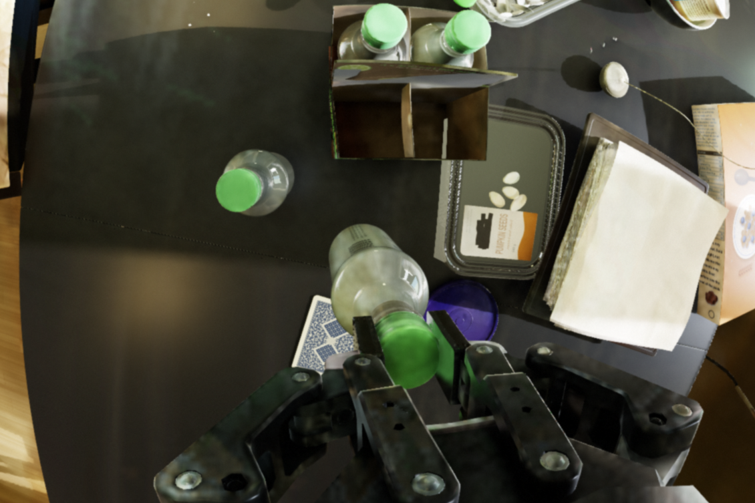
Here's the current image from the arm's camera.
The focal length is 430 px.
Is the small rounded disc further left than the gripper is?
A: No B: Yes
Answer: A: No
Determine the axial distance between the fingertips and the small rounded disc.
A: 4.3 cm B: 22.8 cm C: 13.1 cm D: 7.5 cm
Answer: B: 22.8 cm
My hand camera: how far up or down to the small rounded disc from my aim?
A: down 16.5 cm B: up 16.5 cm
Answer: B: up 16.5 cm
